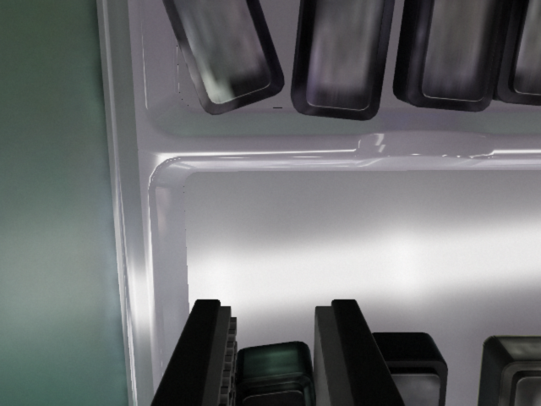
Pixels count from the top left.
Query: Is the dark rectangular block located at (329, 58) less than 5.1 centimeters away from where the picture was taken?
Result: no
Query: How far away does point (471, 32) sit from the point where this was shot? No need to be exact.
Result: ~9 centimeters
Query: Identify the one closer to the camera: point (517, 24) or point (34, 208).
Result: point (517, 24)
Query: How long would a straight line from point (248, 95) to point (517, 24) be? No need to be exact.
Result: ~4 centimeters
